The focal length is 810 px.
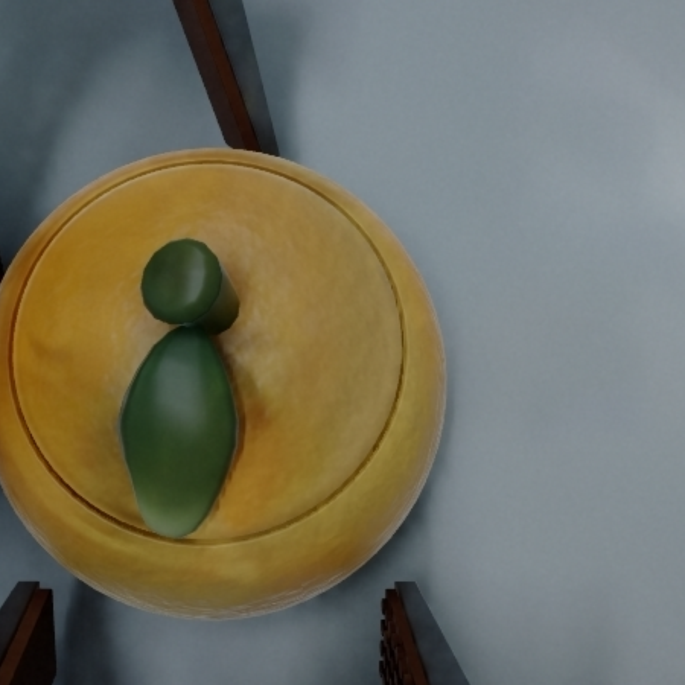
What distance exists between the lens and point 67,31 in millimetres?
233

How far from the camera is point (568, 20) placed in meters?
0.251

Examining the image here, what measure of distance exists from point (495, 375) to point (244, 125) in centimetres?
9.1

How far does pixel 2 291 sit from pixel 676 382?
169 millimetres

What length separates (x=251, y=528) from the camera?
0.139m

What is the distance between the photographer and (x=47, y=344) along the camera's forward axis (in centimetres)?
13.9

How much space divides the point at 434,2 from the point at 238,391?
0.167m

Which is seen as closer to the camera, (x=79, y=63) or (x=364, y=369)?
(x=364, y=369)

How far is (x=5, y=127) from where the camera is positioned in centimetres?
22.3

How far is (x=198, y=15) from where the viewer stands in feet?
0.575

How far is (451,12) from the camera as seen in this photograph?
0.248 metres

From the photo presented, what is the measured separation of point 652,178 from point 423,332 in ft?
0.385

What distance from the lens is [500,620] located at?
0.660 ft

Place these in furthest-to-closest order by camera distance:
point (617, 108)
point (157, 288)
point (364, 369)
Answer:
1. point (617, 108)
2. point (364, 369)
3. point (157, 288)

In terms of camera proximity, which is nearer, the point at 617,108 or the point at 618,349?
the point at 618,349

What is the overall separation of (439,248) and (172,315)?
0.388ft

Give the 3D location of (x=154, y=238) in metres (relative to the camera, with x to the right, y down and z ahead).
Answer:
(-0.034, -0.019, 0.141)

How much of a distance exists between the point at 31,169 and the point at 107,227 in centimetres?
9.2

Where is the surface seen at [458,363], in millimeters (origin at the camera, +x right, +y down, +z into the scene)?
(30, 5, 218)

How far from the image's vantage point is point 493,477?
210 millimetres

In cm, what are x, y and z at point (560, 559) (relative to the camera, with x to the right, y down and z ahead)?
(5.2, 5.2, 20.7)

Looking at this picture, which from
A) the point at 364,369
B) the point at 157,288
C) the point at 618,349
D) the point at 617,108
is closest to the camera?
the point at 157,288
